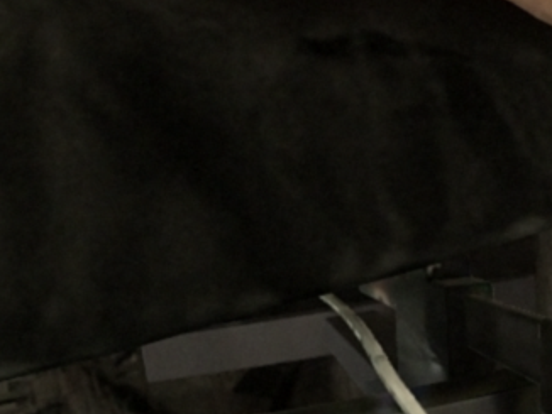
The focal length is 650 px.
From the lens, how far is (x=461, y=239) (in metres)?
0.134

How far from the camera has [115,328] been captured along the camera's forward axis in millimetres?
129

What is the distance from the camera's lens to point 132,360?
997 mm

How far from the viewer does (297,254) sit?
0.132 m

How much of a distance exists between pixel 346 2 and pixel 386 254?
53 millimetres

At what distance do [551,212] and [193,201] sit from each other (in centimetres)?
7.7

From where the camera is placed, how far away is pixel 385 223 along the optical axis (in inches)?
5.24

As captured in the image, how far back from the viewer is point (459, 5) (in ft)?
0.442

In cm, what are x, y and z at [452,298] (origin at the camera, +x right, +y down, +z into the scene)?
(6.2, 3.1, 22.2)

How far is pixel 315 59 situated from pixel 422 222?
0.040 meters

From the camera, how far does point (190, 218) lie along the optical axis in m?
0.130

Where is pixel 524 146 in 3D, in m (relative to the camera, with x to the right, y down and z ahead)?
(0.053, -0.014, 0.134)

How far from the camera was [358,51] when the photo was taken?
0.435ft

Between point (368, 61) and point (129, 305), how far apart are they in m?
0.070

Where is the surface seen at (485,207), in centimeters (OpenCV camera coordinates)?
(4.4, -0.1, 13.4)

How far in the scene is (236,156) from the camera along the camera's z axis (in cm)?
13.0
